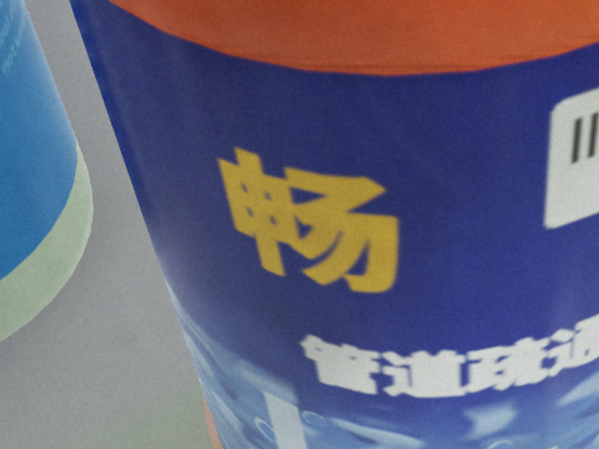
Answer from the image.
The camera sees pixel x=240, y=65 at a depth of 8.6 cm.
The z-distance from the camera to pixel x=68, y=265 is 20.9 cm.
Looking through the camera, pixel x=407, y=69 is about 8.1 cm away.
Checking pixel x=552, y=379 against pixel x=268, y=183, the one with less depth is pixel x=268, y=183.
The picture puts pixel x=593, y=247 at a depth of 10.2 cm.
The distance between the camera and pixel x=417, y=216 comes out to 9.5 cm.
